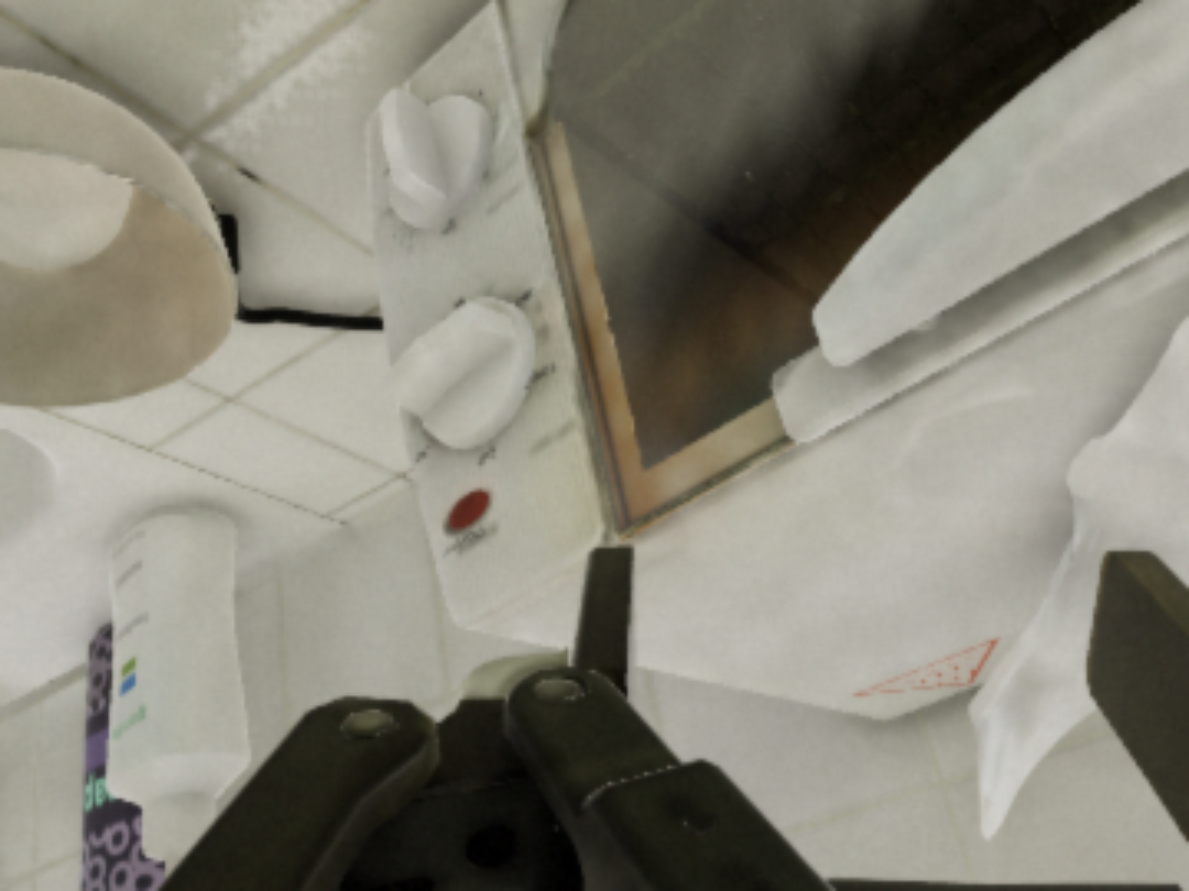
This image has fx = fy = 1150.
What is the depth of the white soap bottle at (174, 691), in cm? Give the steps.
Real size ≈ 6.2 cm
Endpoints: (112, 691), (241, 691)
Size in the image = 241 - 112 = 129 px
Depth = focal length × real size / size in the image = 1150 × 6.2 / 129 = 55.3 cm
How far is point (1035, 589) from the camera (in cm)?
34.2
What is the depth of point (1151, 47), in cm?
16.4
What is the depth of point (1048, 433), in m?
0.25
